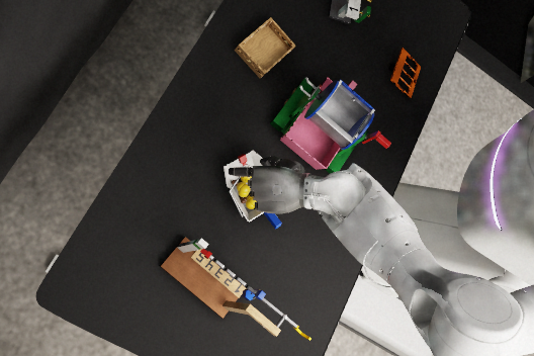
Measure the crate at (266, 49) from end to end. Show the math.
True span ≈ 11.8 cm
Opposite edges: (246, 64), (283, 31)
Span in the image = √((283 - 246)² + (64 - 31)²) = 50 px
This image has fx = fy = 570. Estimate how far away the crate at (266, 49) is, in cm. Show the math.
Distance = focal length · true span / span in the image = 570 · 11.8 / 50 = 134.5 cm
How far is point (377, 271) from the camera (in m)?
0.880
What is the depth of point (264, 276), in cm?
124.2
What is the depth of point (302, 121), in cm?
133.7
